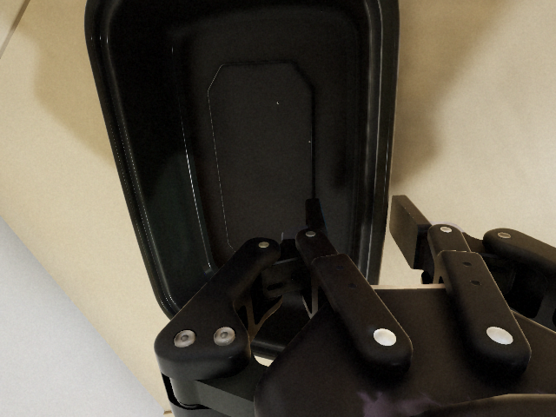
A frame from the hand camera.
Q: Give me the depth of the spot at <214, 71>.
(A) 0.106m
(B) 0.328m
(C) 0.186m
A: C
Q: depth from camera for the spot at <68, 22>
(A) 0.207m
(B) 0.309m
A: A
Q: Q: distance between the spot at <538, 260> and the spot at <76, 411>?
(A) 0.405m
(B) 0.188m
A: A
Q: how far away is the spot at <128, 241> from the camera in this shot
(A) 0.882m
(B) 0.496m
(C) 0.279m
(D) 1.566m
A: C
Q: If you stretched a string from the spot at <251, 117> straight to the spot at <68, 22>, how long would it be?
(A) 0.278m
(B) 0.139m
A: B
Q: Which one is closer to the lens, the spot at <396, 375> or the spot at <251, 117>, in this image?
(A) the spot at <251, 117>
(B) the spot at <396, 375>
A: B
